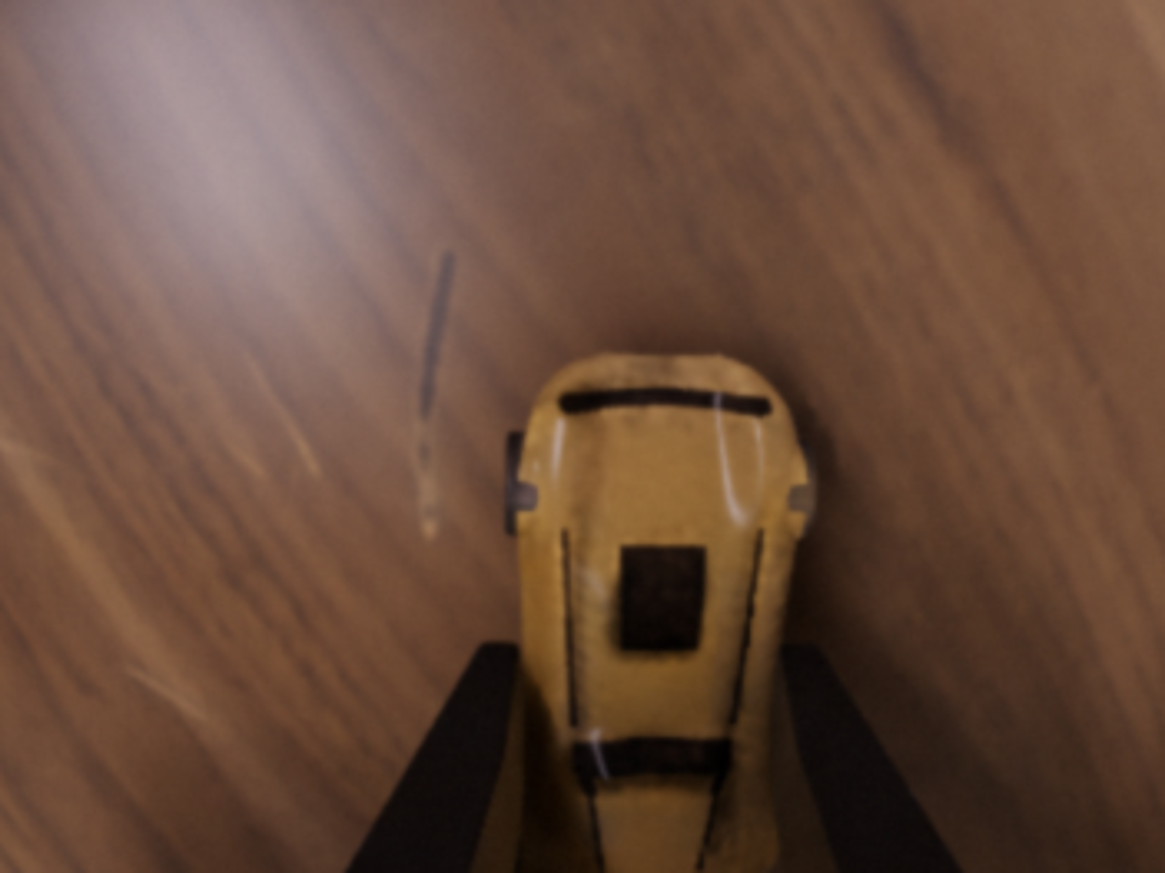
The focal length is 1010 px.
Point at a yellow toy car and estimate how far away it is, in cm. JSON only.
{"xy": [645, 688], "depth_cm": 10.0}
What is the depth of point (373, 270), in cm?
12.7
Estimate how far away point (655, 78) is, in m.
0.13
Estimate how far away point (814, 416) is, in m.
0.14
